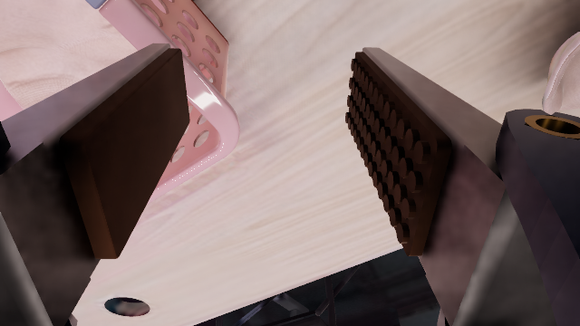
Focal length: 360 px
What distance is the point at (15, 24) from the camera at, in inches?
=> 6.8 inches.
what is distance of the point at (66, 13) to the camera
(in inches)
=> 7.0 inches.
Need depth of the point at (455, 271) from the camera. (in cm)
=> 4.5 centimetres.
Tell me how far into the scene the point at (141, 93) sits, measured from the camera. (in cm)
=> 6.2 centimetres.
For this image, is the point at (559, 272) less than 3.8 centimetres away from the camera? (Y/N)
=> Y.
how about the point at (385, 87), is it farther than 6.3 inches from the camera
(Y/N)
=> N.
